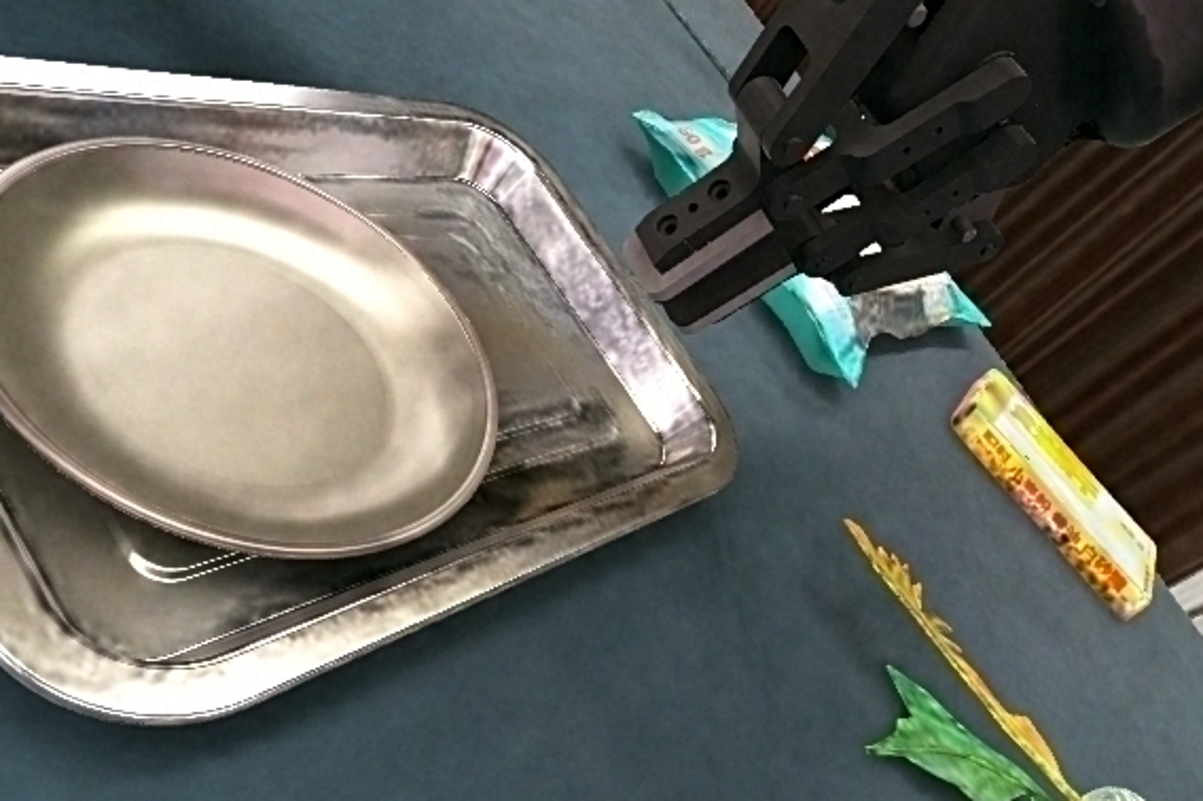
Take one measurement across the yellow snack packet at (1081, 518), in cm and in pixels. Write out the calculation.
True span ≈ 15.2 cm
Edge pixels: (968, 391), (1151, 597)
Span in the image = sqrt((1151 - 968)^2 + (597 - 391)^2) = 276 px
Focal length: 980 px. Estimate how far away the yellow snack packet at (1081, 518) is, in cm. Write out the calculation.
Distance from the camera = focal length * true span / span in the image = 980 * 15.2 / 276 = 54.0 cm
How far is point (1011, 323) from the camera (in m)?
0.749
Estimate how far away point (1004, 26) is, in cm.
23.0
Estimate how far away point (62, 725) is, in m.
0.193
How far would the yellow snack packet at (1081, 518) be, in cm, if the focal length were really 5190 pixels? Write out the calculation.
Distance from the camera = focal length * true span / span in the image = 5190 * 15.2 / 276 = 285.8 cm
